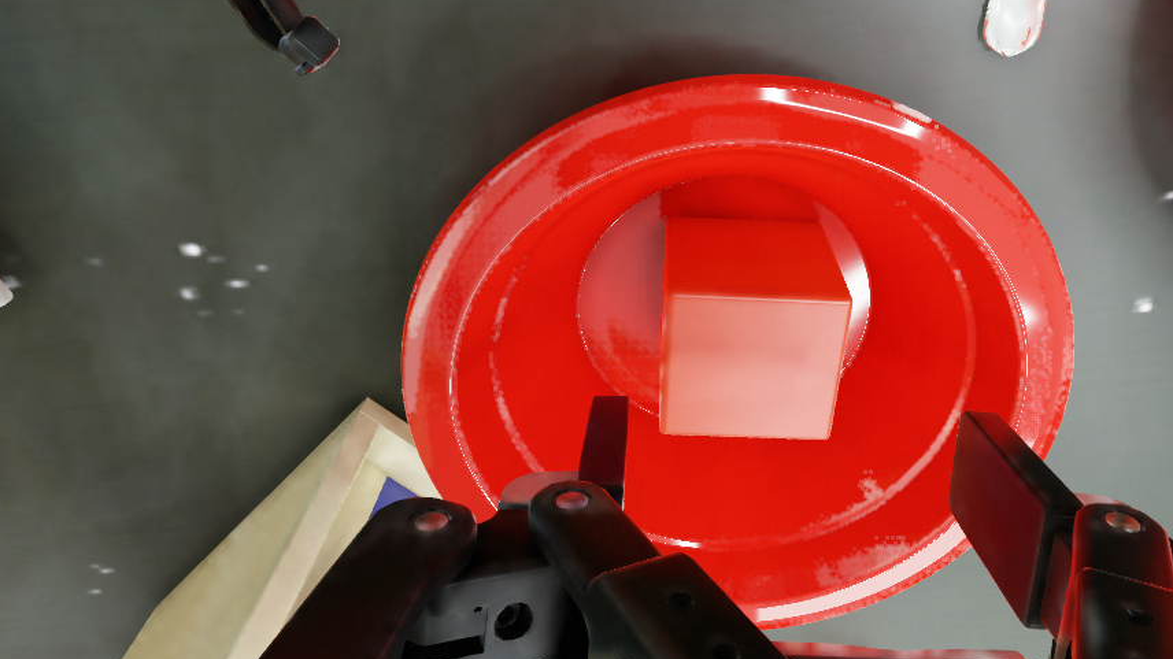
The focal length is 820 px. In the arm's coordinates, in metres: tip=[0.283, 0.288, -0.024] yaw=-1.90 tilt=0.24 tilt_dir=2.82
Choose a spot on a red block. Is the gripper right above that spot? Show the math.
Red block: at (737, 299)
Where the gripper would land: (762, 322)
Error right in the picture ≈ -0.007 m
Error up in the picture ≈ 0.006 m
Picture right, in the arm's axes = (cos(yaw), sin(yaw)) = (cos(-1.90), sin(-1.90)) = (-0.323, -0.946)
Picture up, in the arm's axes = (-sin(yaw), cos(yaw)) = (0.946, -0.323)
Move = error right · picture right + error up · picture up = -0.007 · (-0.323, -0.946) + 0.006 · (0.946, -0.323) = (0.008, 0.005) m
New position = tip + move = (0.283, 0.288) + (0.008, 0.005) = (0.291, 0.293) m
Length of the move = √(0.008² + 0.005²) = 0.009 m
Lined up (within 0.02 m)? 0.009 < 0.02, so yes
